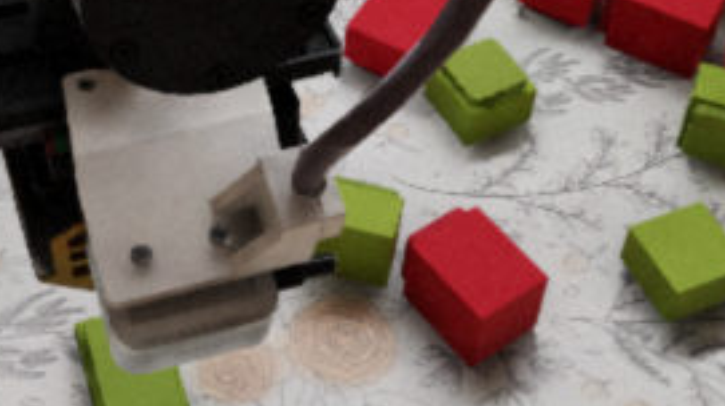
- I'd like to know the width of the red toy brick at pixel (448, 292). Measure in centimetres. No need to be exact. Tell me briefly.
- Around 5 cm, I'd say.
